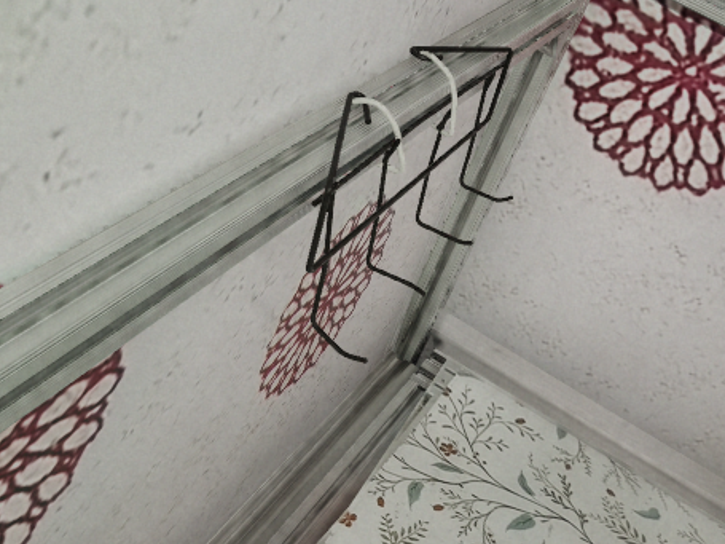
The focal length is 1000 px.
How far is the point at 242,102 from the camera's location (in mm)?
429

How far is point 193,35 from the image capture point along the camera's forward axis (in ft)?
1.192

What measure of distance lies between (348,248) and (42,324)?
0.391 metres

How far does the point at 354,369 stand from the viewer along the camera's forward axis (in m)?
0.929

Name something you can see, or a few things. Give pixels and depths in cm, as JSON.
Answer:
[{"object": "black wire rack", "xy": [325, 198], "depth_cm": 44.4}]

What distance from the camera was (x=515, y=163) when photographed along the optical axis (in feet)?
2.971

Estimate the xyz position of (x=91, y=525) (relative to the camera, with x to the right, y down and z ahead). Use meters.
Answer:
(-0.150, 0.141, 0.557)

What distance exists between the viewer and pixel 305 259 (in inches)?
24.93

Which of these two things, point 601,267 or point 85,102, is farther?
point 601,267

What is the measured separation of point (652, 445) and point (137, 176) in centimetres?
71.5

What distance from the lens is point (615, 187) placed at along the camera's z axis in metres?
0.869

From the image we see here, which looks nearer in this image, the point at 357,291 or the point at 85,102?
the point at 85,102

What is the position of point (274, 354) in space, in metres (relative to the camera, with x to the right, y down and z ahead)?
(-0.061, 0.057, 0.692)

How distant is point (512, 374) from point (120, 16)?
74.2 centimetres

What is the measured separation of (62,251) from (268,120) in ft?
0.435

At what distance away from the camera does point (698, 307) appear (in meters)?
0.880

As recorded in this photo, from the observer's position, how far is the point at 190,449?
640mm

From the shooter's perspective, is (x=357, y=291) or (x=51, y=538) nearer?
(x=51, y=538)
